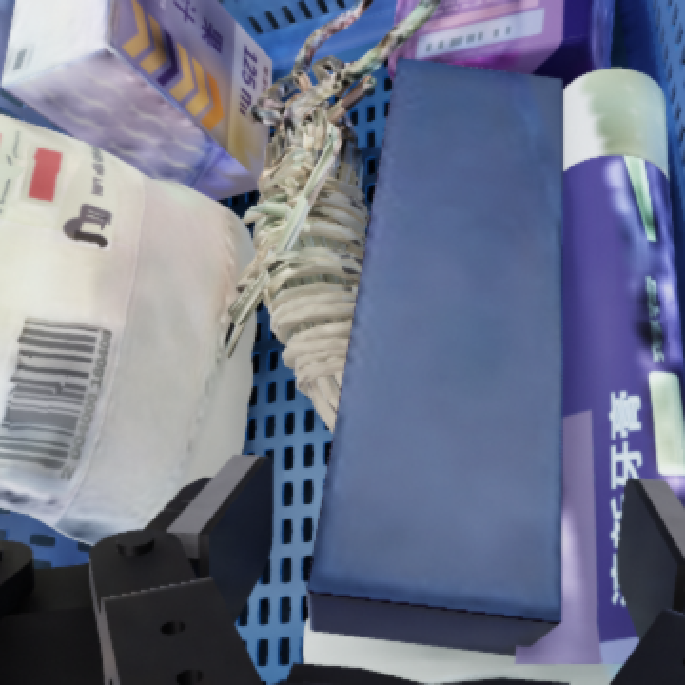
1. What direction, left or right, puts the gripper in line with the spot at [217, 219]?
left
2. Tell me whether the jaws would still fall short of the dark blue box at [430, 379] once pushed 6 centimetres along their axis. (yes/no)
no
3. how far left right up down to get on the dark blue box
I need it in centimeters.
0.4 centimetres to the left, 1.9 centimetres up
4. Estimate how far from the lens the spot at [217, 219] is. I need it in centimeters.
26.7 centimetres
